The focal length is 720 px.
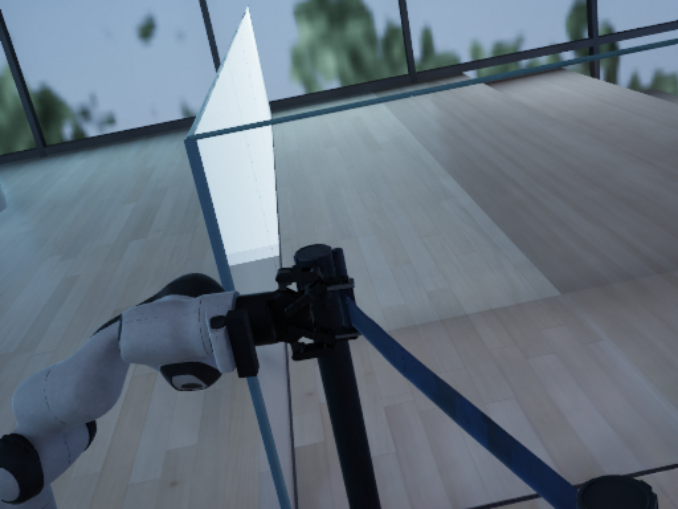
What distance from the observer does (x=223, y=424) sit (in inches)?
94.79

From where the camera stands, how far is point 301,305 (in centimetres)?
99.4

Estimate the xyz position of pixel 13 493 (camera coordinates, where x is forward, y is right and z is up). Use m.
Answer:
(1.180, -0.530, -0.390)

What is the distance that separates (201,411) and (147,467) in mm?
297

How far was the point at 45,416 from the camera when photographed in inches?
46.15

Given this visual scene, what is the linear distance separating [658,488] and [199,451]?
4.380ft

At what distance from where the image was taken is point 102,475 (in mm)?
2269

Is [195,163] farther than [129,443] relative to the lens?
No

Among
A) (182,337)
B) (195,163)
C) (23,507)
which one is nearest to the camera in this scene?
(182,337)

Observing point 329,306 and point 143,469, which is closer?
point 329,306

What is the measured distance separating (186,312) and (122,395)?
1.862 metres

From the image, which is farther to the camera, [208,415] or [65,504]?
[208,415]

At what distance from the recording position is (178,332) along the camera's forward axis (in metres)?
0.991

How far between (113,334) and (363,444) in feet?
1.662

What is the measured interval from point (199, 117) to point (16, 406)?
740mm

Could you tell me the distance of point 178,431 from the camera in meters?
2.419

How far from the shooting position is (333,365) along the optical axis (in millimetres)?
1281

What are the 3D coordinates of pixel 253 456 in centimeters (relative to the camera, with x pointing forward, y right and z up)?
(221.9, -26.2, -62.0)

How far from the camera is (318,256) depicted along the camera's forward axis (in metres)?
1.201

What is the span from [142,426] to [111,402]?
1.380 meters

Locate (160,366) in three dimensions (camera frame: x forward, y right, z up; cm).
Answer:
(104.2, -25.7, -16.1)

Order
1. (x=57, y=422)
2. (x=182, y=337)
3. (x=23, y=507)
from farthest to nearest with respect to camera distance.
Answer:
1. (x=23, y=507)
2. (x=57, y=422)
3. (x=182, y=337)

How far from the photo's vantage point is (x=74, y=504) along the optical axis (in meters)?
2.160
